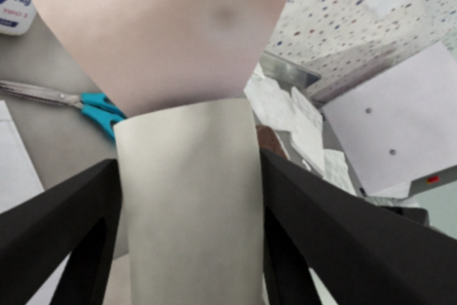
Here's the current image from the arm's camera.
Q: What advance is still needed to bring the fingertips level with the teal handled scissors at x=50, y=97?
A: 12.7 inches
Q: Which direction and how far sideways to align the fingertips with the teal handled scissors at x=50, y=97?
A: left by 7.9 inches
